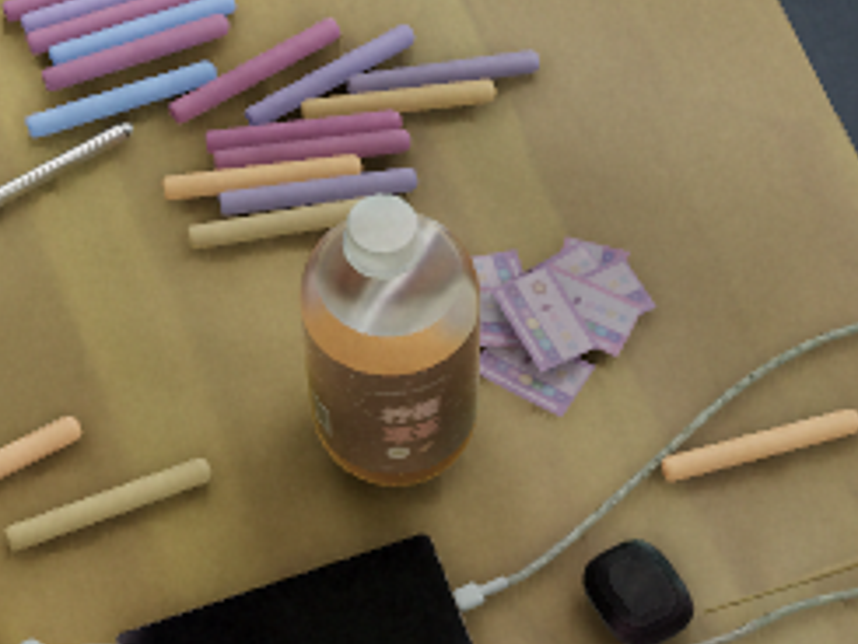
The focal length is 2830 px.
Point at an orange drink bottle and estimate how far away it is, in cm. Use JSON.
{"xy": [376, 372], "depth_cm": 134.4}
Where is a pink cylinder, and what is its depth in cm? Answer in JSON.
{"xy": [85, 22], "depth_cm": 158.6}
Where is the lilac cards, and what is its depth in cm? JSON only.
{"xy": [537, 295], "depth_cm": 151.3}
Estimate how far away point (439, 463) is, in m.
1.441
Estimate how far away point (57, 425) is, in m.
1.459
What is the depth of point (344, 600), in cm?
142.0
